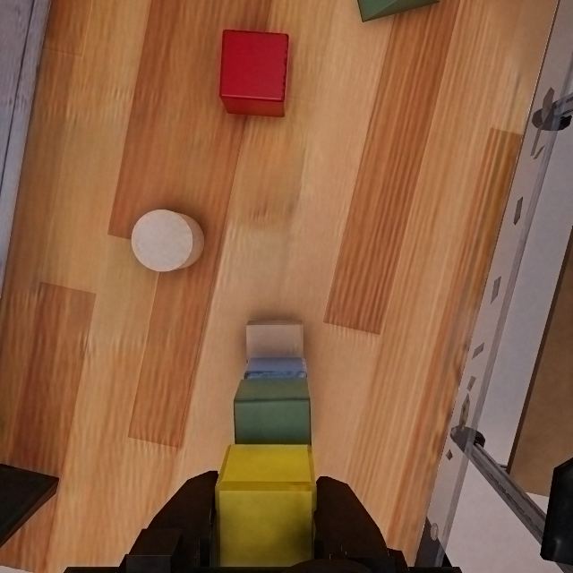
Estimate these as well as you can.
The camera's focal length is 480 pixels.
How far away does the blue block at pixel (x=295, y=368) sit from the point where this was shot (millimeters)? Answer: 218 mm from the camera.
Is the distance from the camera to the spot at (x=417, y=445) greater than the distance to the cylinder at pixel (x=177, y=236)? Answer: yes
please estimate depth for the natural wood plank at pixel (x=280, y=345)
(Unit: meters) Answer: Close to 0.241 m.
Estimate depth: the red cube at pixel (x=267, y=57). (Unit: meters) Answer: It's 0.214 m away.
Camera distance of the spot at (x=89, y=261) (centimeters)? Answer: Around 25.2 cm.
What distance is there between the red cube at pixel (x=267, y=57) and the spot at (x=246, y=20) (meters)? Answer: ~0.043 m
